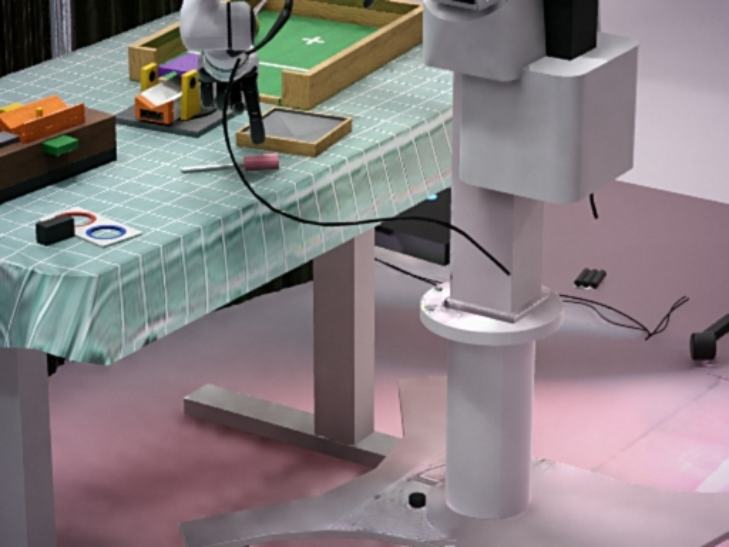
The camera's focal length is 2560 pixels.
The depth of the case at column 100, row 126 is 11 ft.
The depth of pixel column 534, row 137 is 11 ft.
The depth of the white rectangular plate at column 53, row 230 is 10 ft.
The depth of the long angled board at column 44, row 113 is 11 ft.
The depth of the pin at column 262, row 163 is 11 ft.
The depth of pixel column 272, row 269 is 11 ft.
